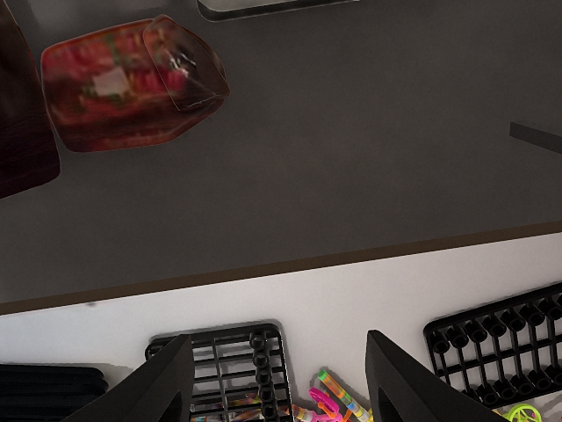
Check which of the yellow toy bicycle at pixel (517,408) and point (156,112) is farther from the camera.
Point (156,112)
Check which of the black grid tray at pixel (503,384) and point (383,419) is farther from the camera.
The black grid tray at pixel (503,384)
From this vantage point, how far off is point (36,362)? A rough figure will do. Write numbers in words.
Thirty-one centimetres
I'd like the distance from the camera to point (517,365). A rough figure will do. Write numbers in words.
Thirty-three centimetres
Checking: how far is point (222,367) from my camera right now? A rough figure will do. Write numbers in words.
Thirty-two centimetres
Camera distance of point (336,369)? A rough figure will do. Write numbers in words.
Thirty-three centimetres
